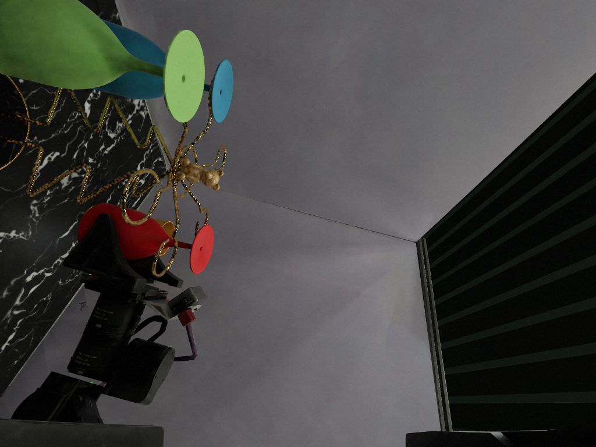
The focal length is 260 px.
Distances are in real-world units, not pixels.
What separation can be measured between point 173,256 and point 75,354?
0.607ft

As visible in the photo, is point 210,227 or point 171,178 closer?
point 171,178

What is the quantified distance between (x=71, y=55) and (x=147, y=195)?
0.67 meters

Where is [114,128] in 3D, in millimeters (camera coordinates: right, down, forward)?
(-416, -216, 583)

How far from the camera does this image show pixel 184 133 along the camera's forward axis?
0.27 meters

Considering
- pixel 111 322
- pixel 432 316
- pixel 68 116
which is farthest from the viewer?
pixel 432 316

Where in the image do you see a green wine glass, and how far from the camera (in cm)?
(61, 53), 20.8 cm

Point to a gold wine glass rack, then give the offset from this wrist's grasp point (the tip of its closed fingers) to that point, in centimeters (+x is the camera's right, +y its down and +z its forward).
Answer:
(9, 129), offset (-40.1, -20.3, 27.0)

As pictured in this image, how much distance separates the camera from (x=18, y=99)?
364 millimetres

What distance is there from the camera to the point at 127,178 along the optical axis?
2.203 ft

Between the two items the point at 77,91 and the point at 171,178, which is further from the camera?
the point at 77,91

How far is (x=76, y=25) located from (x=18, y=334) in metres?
0.57

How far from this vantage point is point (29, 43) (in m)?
0.20

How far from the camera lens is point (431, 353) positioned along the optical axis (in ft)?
2.41

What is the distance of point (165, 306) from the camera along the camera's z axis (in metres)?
0.36

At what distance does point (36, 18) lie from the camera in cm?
19.6

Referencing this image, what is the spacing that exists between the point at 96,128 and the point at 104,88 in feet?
0.18

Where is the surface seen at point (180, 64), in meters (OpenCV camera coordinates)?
(-0.102, -0.137, 0.222)

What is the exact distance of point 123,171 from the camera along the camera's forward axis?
64.8 cm
